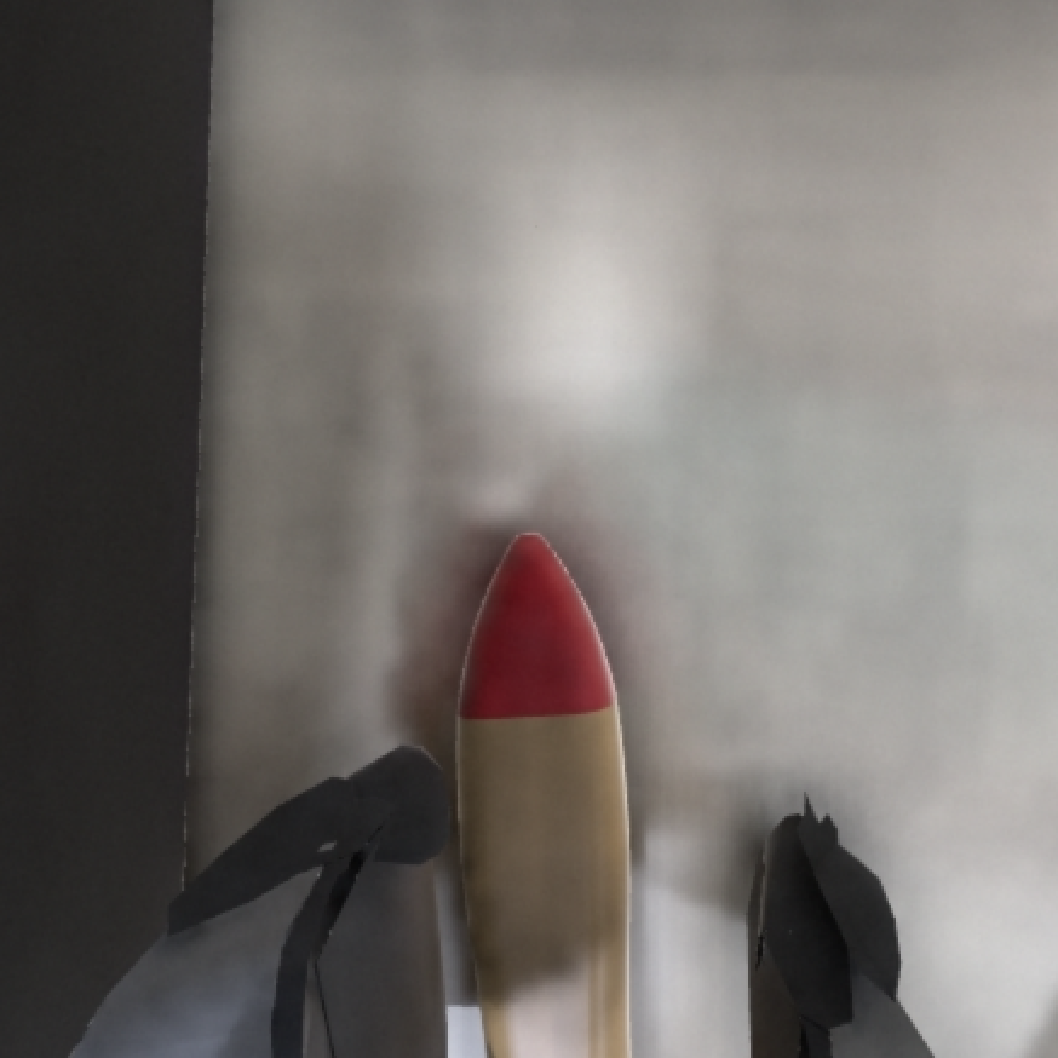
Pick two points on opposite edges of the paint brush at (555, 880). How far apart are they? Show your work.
Actual size ≈ 2.3 cm
Endpoints: (464, 883), (628, 878)
Apparent size = √((628 − 464)² + (883 − 878)²) = 164 px
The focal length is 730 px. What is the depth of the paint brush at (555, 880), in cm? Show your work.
Distance = focal length × actual size / apparent size = 730 × 2.3 / 164 = 10.2 cm
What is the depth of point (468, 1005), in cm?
11.4
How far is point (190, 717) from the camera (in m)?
0.12
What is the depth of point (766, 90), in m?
0.12
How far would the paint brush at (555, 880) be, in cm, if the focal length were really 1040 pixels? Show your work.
Distance = focal length × actual size / apparent size = 1040 × 2.3 / 164 = 14.6 cm
